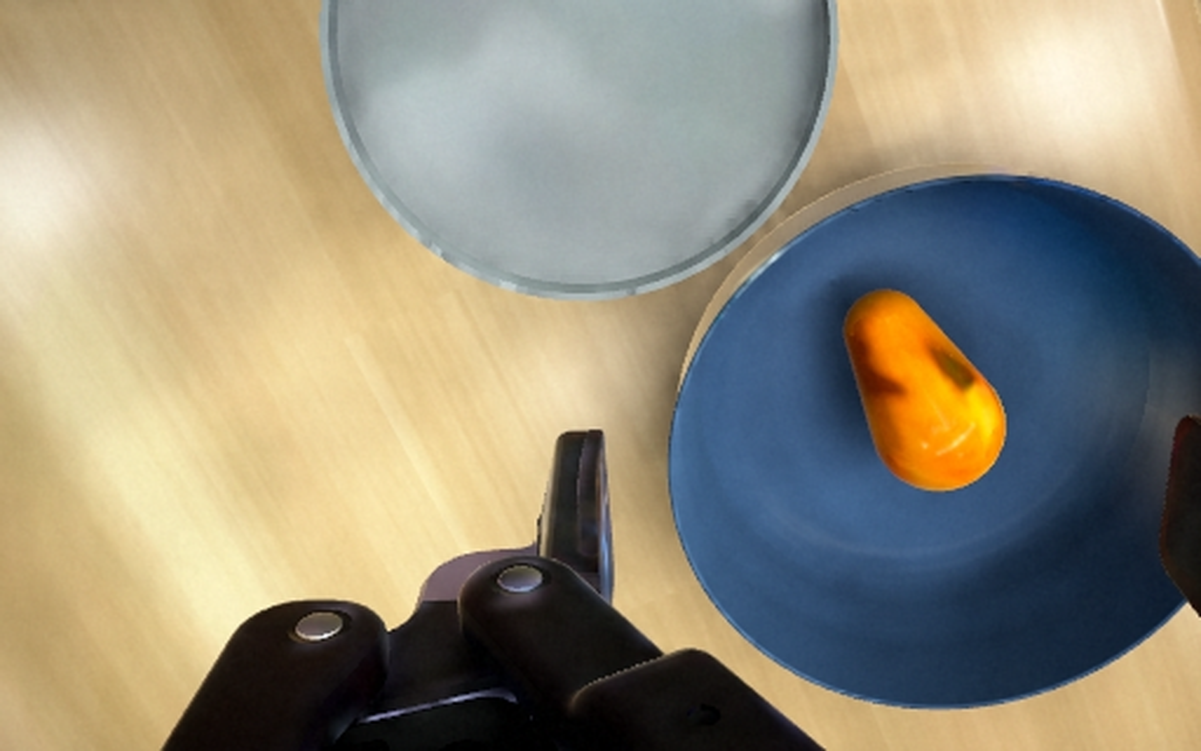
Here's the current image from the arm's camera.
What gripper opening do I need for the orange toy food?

26 mm

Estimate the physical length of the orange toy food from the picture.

44 mm

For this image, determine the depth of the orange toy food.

254 mm

